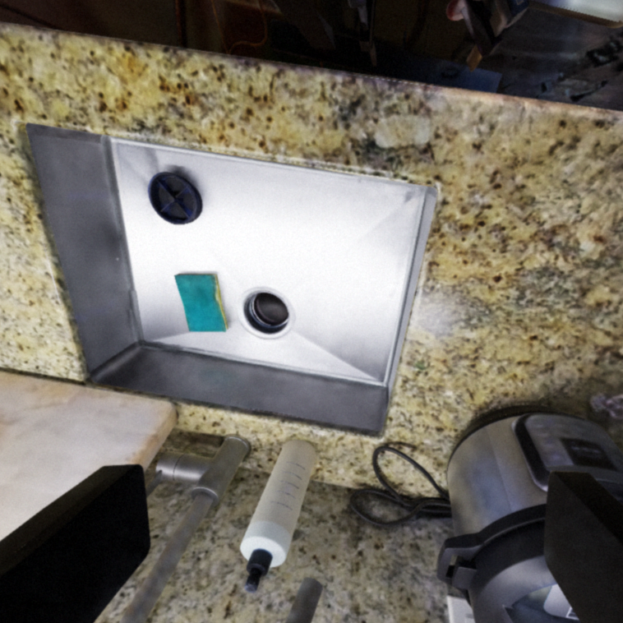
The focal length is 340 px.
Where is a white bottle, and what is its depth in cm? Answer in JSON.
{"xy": [265, 525], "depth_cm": 43.3}
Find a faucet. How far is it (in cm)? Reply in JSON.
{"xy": [228, 459], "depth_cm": 54.8}
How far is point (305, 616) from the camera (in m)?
0.330
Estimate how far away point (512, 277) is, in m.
0.426
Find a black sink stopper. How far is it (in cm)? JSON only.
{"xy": [169, 201], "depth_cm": 56.0}
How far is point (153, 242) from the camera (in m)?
0.616
